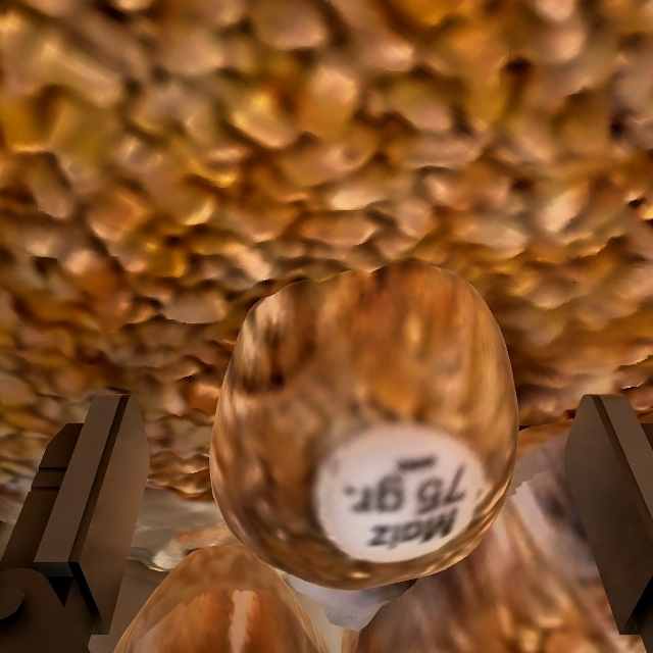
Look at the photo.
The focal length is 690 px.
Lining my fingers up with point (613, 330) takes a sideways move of 5.1 centimeters to the right.
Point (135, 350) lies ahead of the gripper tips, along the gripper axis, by 0.6 centimeters.
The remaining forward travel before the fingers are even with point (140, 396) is 0.8 centimeters.
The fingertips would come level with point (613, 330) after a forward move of 0.6 centimeters.
